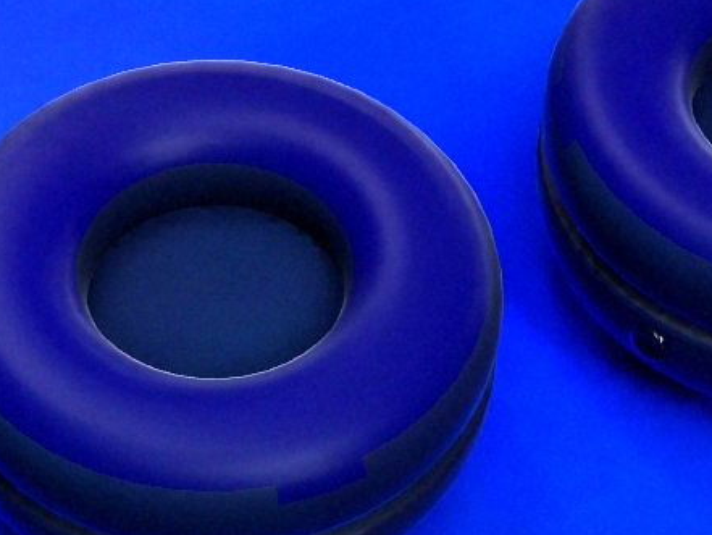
> Guess how far pixel 603,304 is from the lens.
36.1 centimetres
> Estimate the distance from the camera to the dark blue ear cup at 226,261.
35.0 centimetres
> Quick one: depth of pixel 241,88?
35.5 centimetres
> please estimate depth for pixel 452,96
41.7 centimetres
